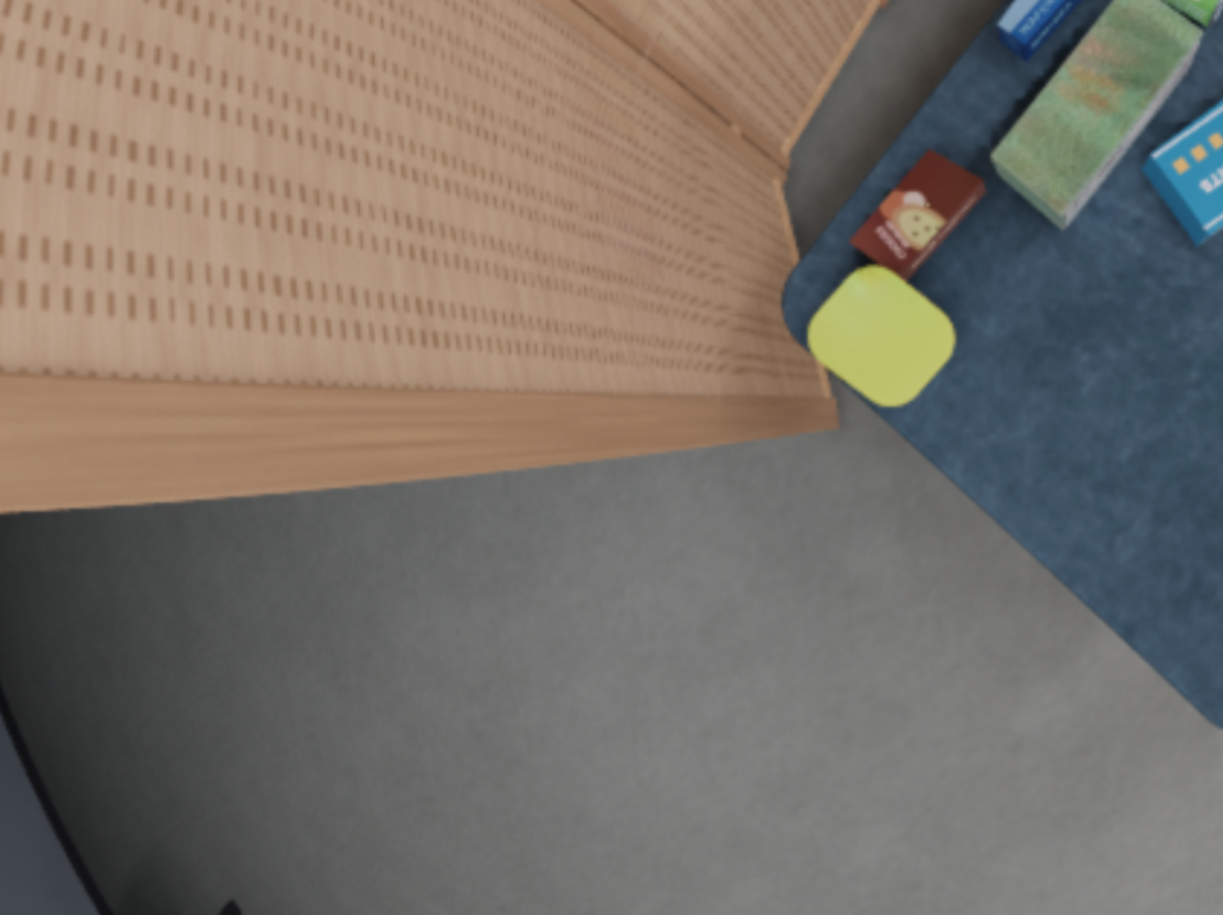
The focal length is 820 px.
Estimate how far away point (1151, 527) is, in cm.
75.1
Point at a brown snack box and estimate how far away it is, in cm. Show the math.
Pixel: (936, 210)
Endpoints: (891, 189), (946, 237)
Apparent span = sqrt((946 - 891)^2 + (237 - 189)^2) = 73 px
Physical span ≈ 7.7 cm
Depth = focal length * physical span / apparent span = 820 * 7.7 / 73 = 86.5 cm
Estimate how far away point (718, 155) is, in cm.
136.0
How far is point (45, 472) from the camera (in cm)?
28.9
